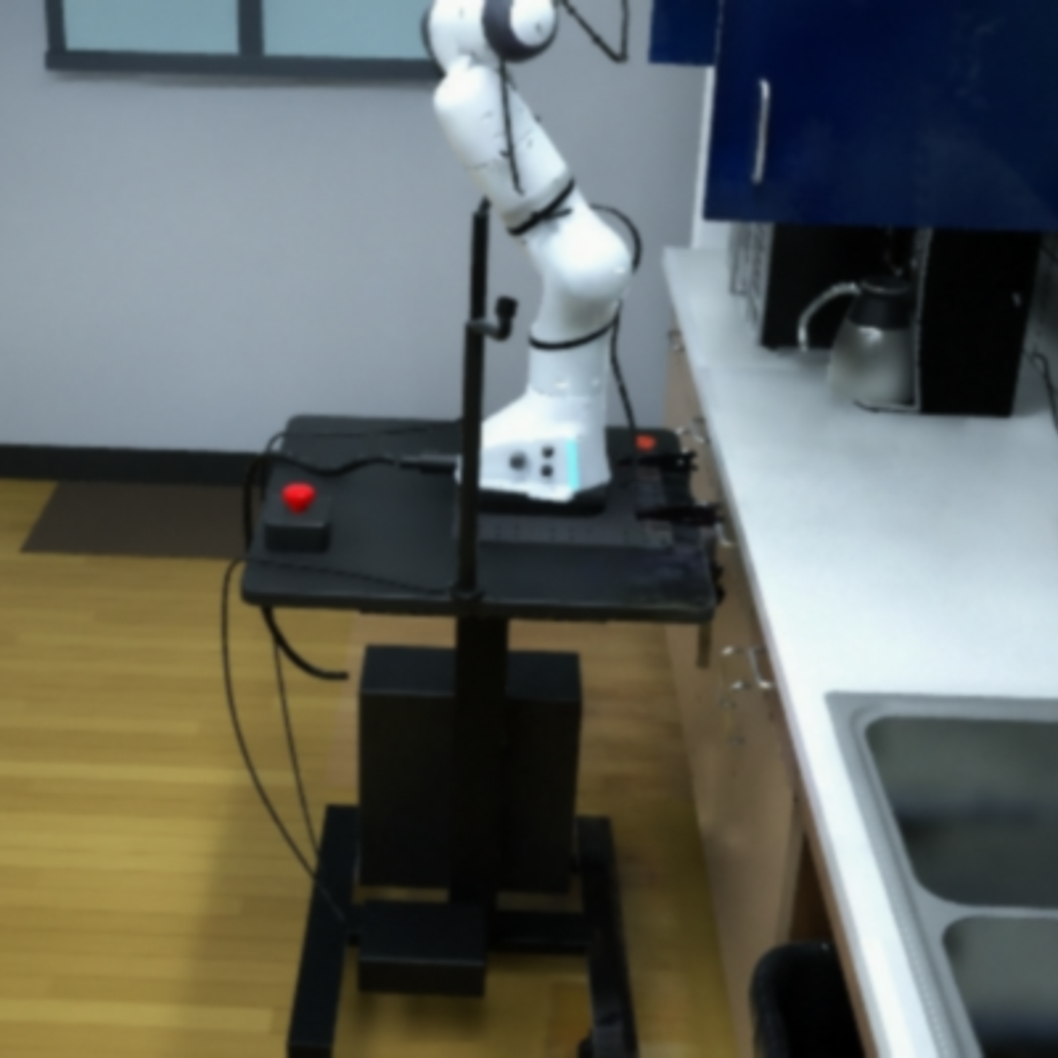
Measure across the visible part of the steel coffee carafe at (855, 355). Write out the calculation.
Physical size ≈ 20.0 cm
Edge pixels: (855, 283), (855, 401)
Apparent size = 401 − 283 = 118 px
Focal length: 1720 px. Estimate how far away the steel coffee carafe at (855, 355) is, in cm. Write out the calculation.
Distance = focal length × physical size / apparent size = 1720 × 20.0 / 118 = 291.5 cm
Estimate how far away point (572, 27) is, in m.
4.09
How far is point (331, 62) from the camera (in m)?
4.09
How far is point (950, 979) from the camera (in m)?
1.65
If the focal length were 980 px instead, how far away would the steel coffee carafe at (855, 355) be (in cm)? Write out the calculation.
Distance = focal length × physical size / apparent size = 980 × 20.0 / 118 = 166.1 cm
